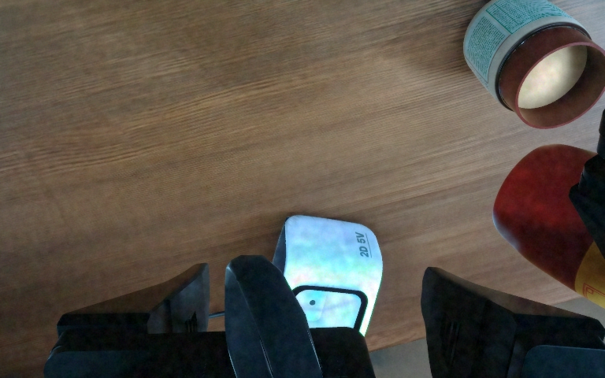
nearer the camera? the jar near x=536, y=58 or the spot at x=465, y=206 The jar near x=536, y=58.
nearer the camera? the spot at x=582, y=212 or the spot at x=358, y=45 The spot at x=582, y=212.
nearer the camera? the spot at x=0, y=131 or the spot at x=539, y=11 The spot at x=539, y=11.
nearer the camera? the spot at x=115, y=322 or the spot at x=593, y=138 The spot at x=115, y=322.
